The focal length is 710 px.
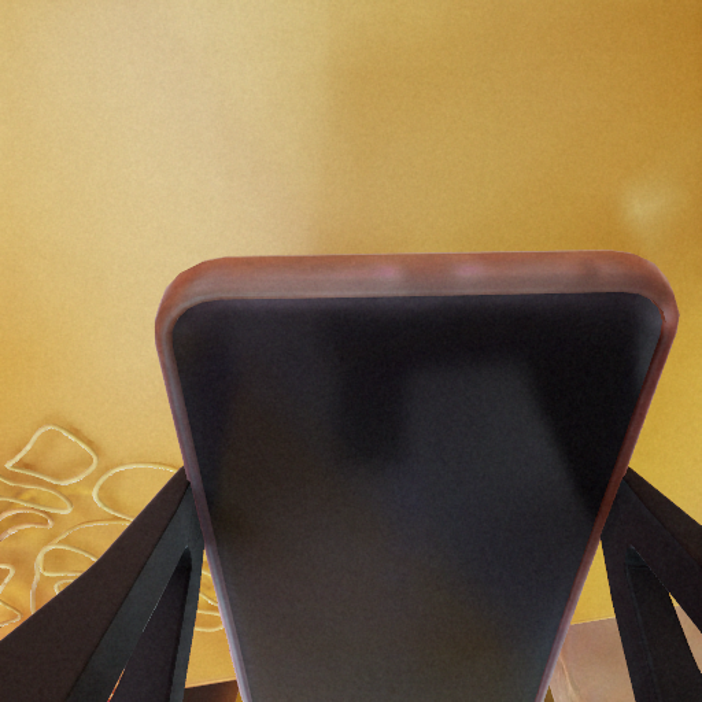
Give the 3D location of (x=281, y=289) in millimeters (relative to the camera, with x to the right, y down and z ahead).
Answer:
(-9, -8, 96)

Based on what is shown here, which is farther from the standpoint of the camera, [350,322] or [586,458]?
[586,458]

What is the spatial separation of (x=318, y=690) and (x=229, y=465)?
88mm

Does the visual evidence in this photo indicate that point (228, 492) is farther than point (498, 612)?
No

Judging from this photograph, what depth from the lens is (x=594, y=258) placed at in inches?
3.89

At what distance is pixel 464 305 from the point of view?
99 millimetres

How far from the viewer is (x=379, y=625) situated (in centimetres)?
15.9

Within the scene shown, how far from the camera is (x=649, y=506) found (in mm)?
115

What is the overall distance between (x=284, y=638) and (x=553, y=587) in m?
0.061

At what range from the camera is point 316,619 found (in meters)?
0.156

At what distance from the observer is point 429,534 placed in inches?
5.36

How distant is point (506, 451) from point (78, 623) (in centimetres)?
7.1

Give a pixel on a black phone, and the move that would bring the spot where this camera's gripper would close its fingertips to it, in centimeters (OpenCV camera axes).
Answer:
(366,495), offset (-0.7, 0.0, -0.8)

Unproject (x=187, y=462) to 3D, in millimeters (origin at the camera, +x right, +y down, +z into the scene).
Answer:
(-28, 19, 120)

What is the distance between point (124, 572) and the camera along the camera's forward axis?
3.84 inches

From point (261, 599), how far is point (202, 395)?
62mm

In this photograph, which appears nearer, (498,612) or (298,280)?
(298,280)

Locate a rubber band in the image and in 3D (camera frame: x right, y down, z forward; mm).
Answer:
(81, 442), at (-86, 29, 226)

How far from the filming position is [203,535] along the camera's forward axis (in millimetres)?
134
